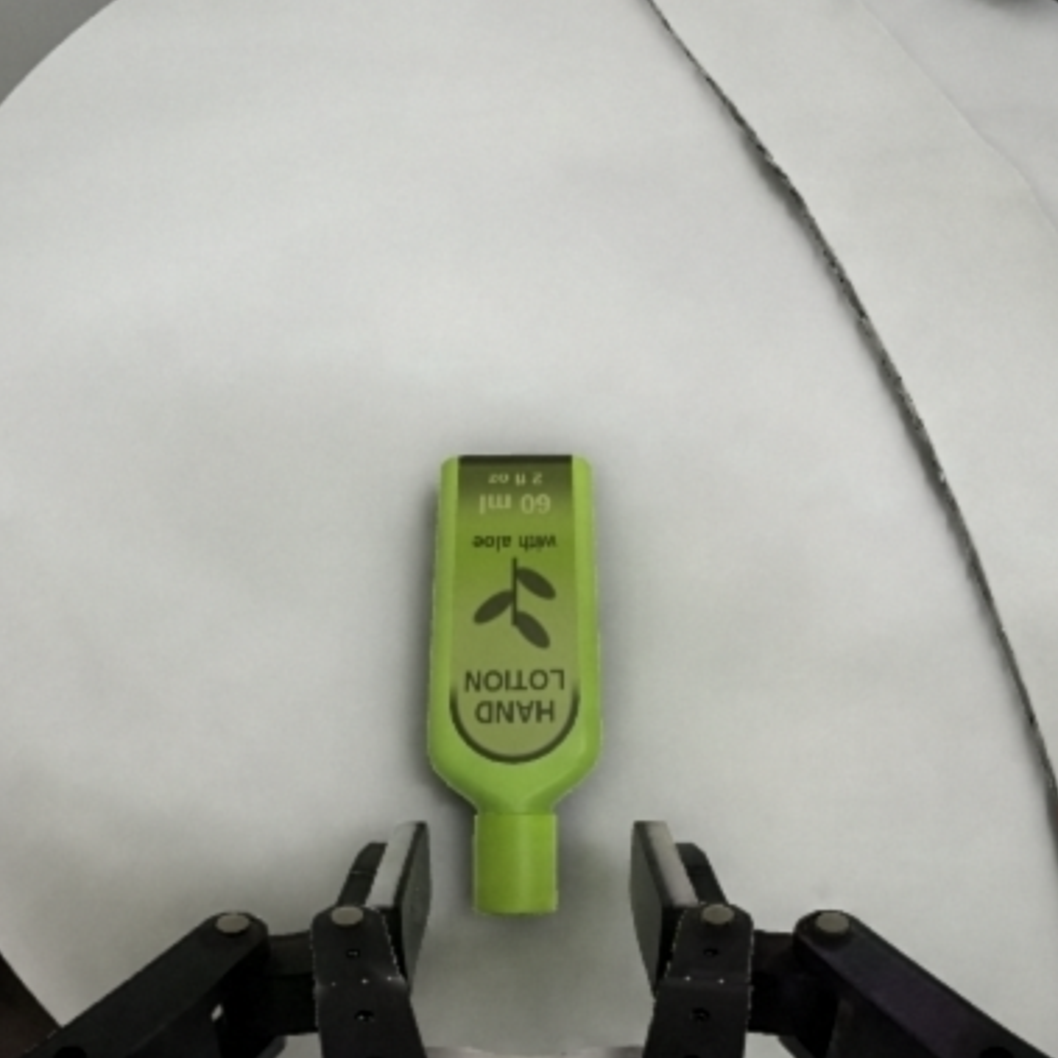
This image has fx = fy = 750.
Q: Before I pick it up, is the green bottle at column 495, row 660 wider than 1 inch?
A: Yes
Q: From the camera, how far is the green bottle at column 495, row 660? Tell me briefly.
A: 7.0 inches or so.
